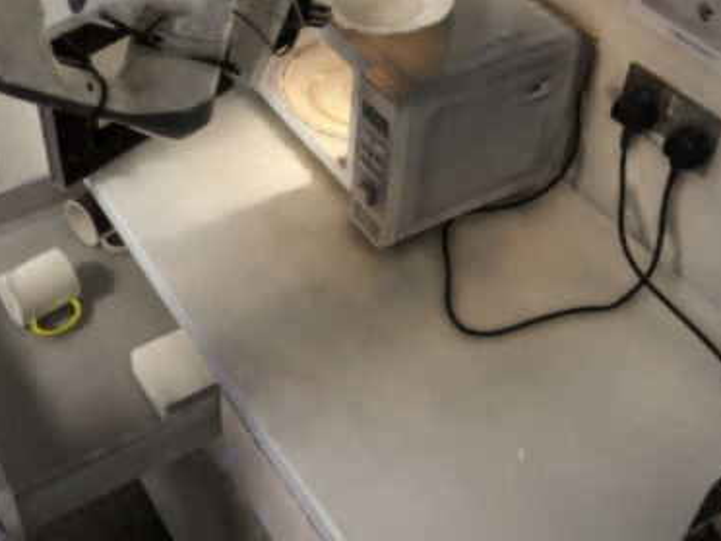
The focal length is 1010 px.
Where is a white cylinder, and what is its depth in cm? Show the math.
Pixel: (35, 280)
Edge pixels: (26, 262), (61, 333)
Size in the image = √((61 - 26)² + (333 - 262)²) = 79 px
Actual size ≈ 11.6 cm
Depth = focal length · actual size / size in the image = 1010 · 11.6 / 79 = 148.3 cm
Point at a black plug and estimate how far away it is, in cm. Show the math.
Pixel: (642, 121)
Edge pixels: (618, 122), (654, 111)
Size in the image = √((654 - 618)² + (122 - 111)²) = 38 px
Actual size ≈ 4.6 cm
Depth = focal length · actual size / size in the image = 1010 · 4.6 / 38 = 122.3 cm
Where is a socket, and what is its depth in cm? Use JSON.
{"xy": [696, 115], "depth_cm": 117.9}
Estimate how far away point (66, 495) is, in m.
1.26
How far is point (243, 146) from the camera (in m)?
1.50
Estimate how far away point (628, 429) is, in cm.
112.8
